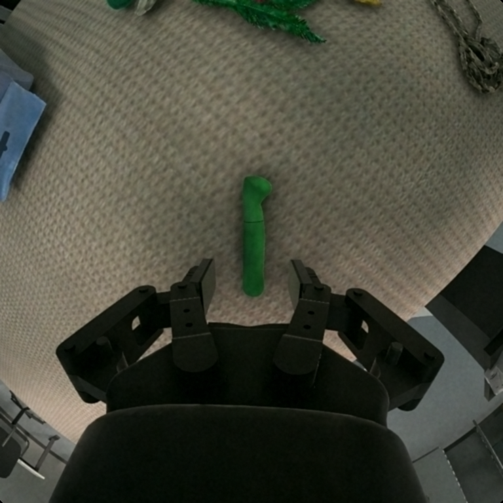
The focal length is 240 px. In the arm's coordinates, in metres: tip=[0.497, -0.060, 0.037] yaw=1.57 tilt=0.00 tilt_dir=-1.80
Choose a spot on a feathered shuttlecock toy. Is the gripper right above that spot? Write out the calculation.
Feathered shuttlecock toy: at (292, 24)
Spot straight below the gripper: (252, 272)
Offset right in the image ≈ 0.025 m
Offset up in the image ≈ 0.165 m
Image right, in the arm's axes = (cos(yaw), sin(yaw)) = (cos(1.57), sin(1.57)) = (0.001, 1.000)
Image up, in the arm's axes = (-sin(yaw), cos(yaw)) = (-1.000, 0.001)
Move = offset right × image right + offset up × image up = 0.025 × (0.001, 1.000) + 0.165 × (-1.000, 0.001) = (-0.165, 0.025) m
New position = tip + move = (0.497, -0.060) + (-0.165, 0.025) = (0.332, -0.035) m
Distance to move = √((-0.165)² + 0.025²) = 0.167 m
Lined up (within 0.02 m)? 0.167 ≥ 0.02, so no
